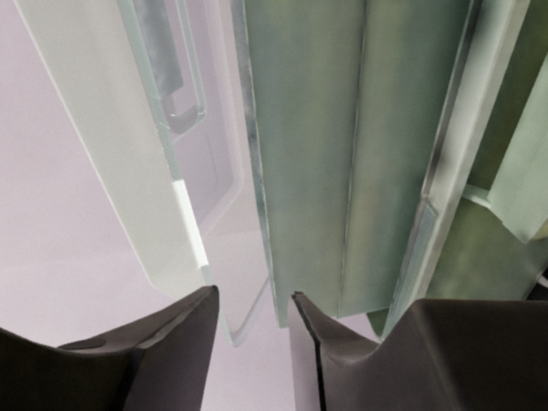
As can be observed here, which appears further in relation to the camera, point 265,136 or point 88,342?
point 265,136

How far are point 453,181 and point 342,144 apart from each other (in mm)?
52

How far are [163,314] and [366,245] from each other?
153 mm

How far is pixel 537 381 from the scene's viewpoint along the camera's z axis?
0.023 m

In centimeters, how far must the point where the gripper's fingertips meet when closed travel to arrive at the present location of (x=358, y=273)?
12.3

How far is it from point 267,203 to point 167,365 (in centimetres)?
11.5

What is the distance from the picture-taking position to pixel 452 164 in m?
0.146

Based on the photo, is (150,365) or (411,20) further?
(411,20)

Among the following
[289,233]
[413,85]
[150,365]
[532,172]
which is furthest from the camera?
[289,233]

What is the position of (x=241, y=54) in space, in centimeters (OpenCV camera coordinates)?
(-2.7, -12.6, 28.5)

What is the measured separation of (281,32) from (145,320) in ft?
0.368

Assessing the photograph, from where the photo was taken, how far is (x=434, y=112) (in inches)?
6.56

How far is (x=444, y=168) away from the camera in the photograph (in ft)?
0.500

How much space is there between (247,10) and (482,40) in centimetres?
8.3

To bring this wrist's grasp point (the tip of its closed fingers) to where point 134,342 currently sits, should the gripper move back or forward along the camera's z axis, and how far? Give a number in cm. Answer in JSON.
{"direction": "back", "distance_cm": 6.4}

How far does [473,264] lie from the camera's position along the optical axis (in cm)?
21.6

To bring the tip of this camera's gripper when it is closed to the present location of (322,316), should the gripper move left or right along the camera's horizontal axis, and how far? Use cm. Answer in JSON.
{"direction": "right", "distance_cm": 2.3}

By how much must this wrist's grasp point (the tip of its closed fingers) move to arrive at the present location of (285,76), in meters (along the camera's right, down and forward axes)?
(0.014, -0.085, 0.010)

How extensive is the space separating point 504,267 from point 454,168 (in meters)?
0.124

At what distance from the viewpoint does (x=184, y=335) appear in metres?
0.091

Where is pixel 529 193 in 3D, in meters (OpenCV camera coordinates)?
(0.098, -0.005, 0.131)

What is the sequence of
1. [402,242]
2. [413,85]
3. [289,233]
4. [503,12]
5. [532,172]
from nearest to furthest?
[503,12]
[532,172]
[413,85]
[289,233]
[402,242]

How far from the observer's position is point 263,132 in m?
0.158

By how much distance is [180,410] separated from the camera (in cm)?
8.9

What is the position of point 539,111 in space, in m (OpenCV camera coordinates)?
(0.095, -0.034, 0.123)

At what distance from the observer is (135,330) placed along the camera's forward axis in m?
0.078

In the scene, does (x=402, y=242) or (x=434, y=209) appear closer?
(x=434, y=209)
